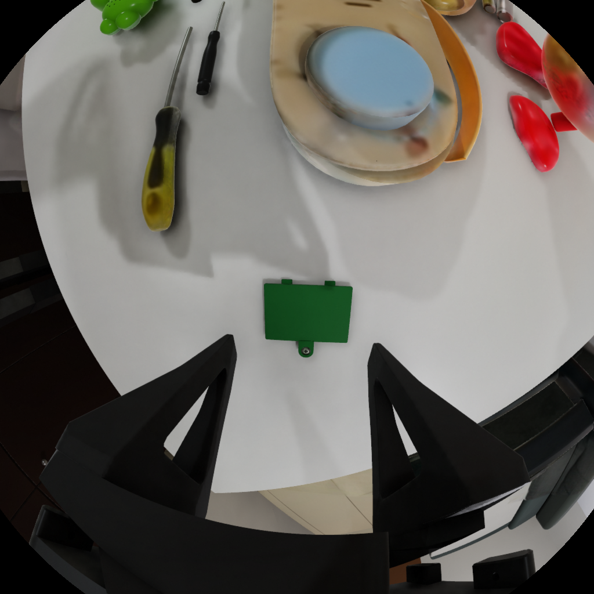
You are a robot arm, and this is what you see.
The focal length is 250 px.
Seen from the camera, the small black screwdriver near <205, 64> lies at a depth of 4 in.
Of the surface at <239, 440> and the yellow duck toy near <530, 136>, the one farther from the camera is the surface at <239, 440>.
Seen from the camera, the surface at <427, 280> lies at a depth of 5 in.
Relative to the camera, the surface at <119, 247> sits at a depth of 5 in.
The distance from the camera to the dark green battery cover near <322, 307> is 5 in.
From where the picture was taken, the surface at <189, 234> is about 5 in away.
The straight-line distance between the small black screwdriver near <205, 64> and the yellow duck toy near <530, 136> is 8 in.
